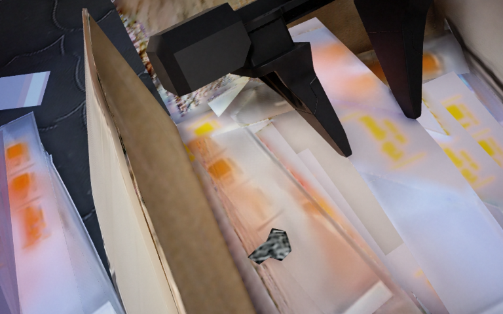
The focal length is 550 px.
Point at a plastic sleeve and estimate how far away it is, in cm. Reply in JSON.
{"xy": [21, 140], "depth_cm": 52.7}
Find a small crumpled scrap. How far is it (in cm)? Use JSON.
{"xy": [279, 252], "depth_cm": 39.6}
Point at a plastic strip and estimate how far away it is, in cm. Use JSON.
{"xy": [23, 97], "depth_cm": 56.6}
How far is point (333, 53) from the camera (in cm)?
36.1
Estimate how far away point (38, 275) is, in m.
0.441
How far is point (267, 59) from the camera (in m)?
0.257
